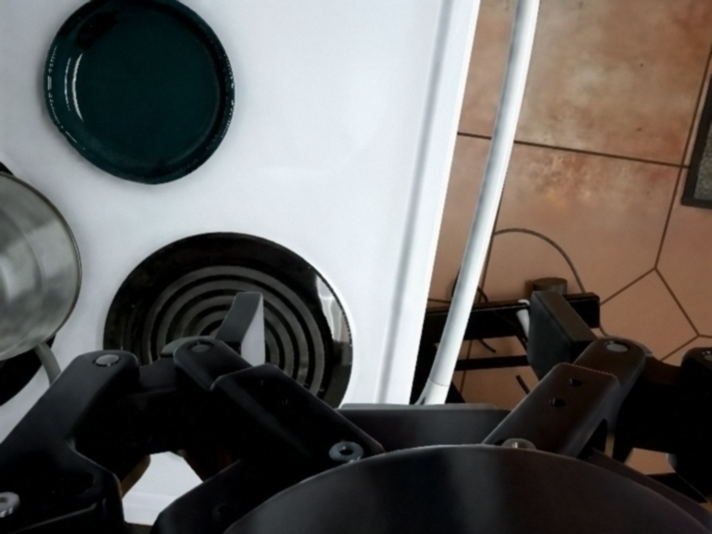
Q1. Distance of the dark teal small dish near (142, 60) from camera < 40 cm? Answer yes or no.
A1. no

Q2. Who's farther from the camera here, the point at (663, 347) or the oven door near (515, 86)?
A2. the point at (663, 347)

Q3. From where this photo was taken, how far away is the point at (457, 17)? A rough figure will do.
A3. roughly 47 cm

